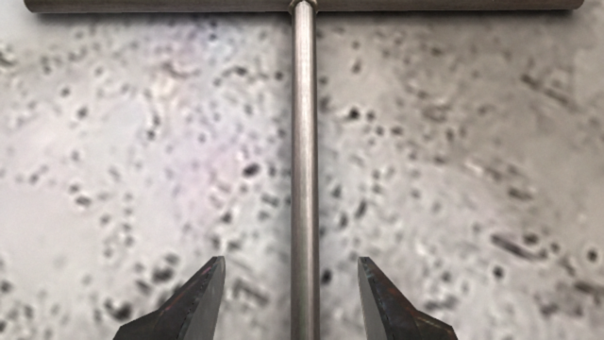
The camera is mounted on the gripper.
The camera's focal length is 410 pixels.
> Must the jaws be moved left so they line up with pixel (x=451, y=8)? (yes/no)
No.
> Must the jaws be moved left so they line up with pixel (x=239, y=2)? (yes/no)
Yes.
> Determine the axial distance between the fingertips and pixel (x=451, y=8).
6.6cm.
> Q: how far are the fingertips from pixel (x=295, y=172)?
3.0cm.
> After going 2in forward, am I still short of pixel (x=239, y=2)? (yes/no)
Yes.
